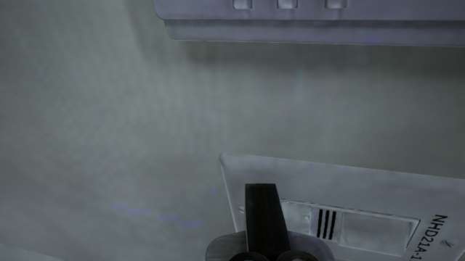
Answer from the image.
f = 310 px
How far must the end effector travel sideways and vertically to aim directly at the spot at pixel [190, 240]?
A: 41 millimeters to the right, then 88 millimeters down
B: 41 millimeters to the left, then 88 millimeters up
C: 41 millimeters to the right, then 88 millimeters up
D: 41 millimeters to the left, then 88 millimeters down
D

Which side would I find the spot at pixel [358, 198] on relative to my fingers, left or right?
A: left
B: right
B

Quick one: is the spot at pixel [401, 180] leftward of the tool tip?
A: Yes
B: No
B

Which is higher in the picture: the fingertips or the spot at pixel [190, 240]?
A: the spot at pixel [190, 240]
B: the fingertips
B

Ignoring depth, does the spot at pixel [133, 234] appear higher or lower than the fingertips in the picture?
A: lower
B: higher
A

